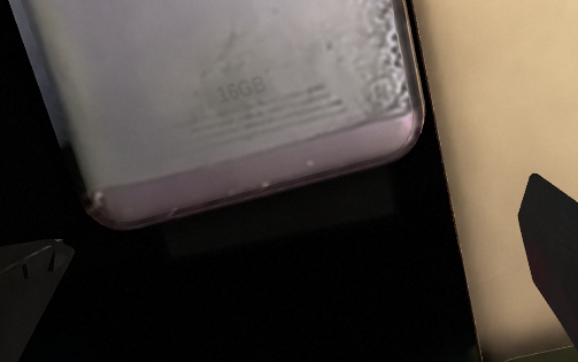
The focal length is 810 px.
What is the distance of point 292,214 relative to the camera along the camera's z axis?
16.9 cm

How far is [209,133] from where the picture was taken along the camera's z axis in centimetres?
15.4

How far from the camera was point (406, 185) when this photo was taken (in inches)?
6.63

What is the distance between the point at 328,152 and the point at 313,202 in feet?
0.05

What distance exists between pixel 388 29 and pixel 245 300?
0.216 feet

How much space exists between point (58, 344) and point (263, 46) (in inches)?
3.17

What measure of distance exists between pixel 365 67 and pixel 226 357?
0.237ft

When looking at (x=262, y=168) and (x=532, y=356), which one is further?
(x=532, y=356)

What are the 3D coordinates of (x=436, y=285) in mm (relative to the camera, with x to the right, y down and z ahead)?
(32, 23, 176)

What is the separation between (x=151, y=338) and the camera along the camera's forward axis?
0.18m

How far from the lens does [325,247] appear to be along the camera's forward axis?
0.564 ft

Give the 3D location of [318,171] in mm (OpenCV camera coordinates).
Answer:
(6, -2, 158)

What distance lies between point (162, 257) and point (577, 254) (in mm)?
89

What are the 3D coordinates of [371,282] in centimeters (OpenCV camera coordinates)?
(1.8, 2.2, 17.5)

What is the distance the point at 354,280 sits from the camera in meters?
0.17

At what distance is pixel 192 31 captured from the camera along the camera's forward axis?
14.7 cm

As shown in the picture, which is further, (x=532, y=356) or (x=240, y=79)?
(x=532, y=356)

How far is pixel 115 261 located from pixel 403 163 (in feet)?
0.21

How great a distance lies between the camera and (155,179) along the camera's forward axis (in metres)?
0.16

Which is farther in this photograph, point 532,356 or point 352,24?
point 532,356

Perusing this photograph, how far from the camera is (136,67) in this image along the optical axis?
0.15 metres
